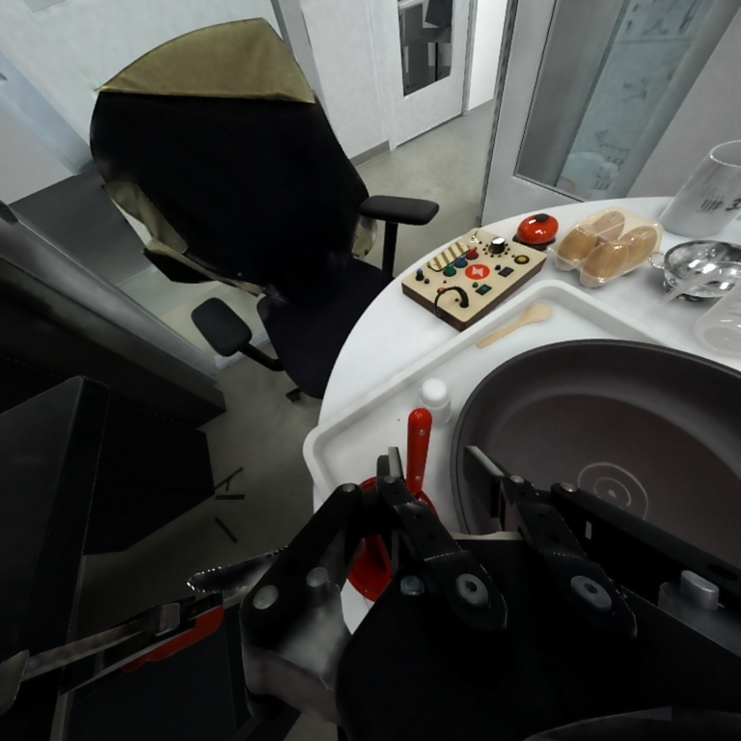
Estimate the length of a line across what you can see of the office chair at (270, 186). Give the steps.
True span: about 66.9 cm
Endpoints: (169, 280), (333, 128)
Span in the image = sqrt((333 - 169)^2 + (280 - 128)^2) = 224 px
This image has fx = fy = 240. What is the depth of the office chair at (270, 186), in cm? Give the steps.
Distance from the camera = focal length * true span / span in the image = 240 * 66.9 / 224 = 71.7 cm
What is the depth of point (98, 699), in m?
0.65
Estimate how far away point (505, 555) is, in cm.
7.3
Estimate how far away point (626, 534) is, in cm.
7.9
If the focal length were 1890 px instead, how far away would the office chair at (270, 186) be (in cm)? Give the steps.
Distance from the camera = focal length * true span / span in the image = 1890 * 66.9 / 224 = 564.5 cm
